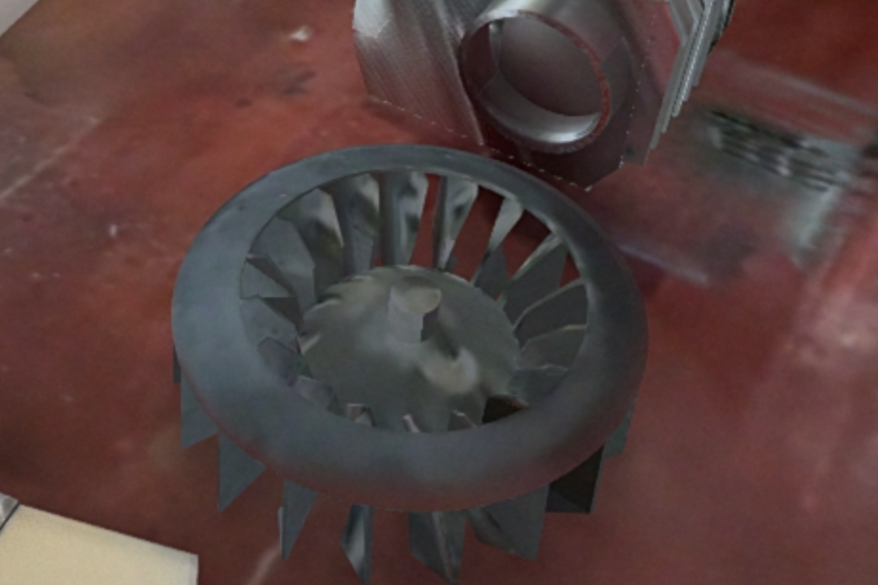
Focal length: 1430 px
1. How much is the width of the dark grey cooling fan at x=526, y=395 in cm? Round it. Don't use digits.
thirteen centimetres
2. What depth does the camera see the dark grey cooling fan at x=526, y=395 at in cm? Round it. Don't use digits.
forty-one centimetres
